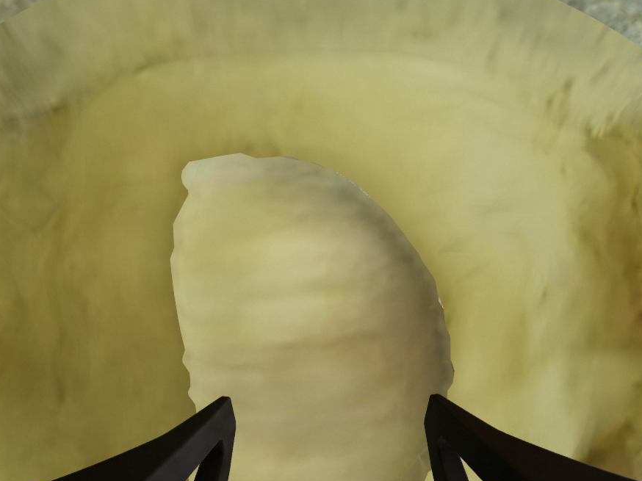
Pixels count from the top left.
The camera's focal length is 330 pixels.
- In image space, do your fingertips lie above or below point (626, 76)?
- In the frame, the fingertips are below point (626, 76).
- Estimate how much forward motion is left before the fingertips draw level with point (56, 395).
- Close to 2.4 cm.
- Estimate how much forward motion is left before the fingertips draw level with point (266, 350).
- Close to 2.1 cm.
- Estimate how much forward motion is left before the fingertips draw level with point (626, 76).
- Close to 3.3 cm.
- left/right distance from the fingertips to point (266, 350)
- Looks like 2.3 cm left.
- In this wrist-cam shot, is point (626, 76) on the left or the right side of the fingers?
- Right, I think.
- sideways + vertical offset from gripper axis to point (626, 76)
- The alignment correction needed for point (626, 76) in the tool frame is 14.4 cm right and 13.4 cm up.
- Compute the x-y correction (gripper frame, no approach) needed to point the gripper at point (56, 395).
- The move is 15.7 cm left and 3.9 cm down.
